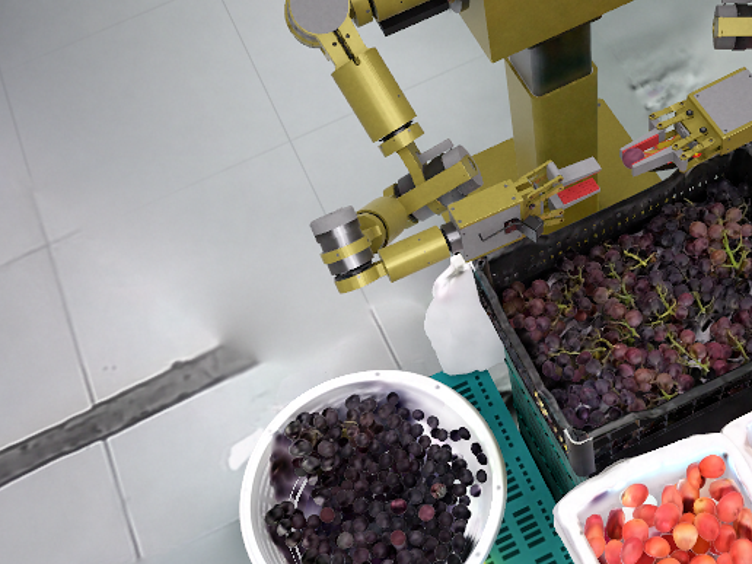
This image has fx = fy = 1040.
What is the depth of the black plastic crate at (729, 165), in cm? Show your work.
Real span ≈ 38.7 cm
Edges: (627, 198), (728, 400)
Apparent span = √((728 − 627)² + (400 − 198)²) = 226 px
Distance from the camera = focal length × real span / apparent span = 1040 × 38.7 / 226 = 178.1 cm
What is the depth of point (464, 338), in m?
1.991
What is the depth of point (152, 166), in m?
3.049
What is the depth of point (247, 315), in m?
2.754
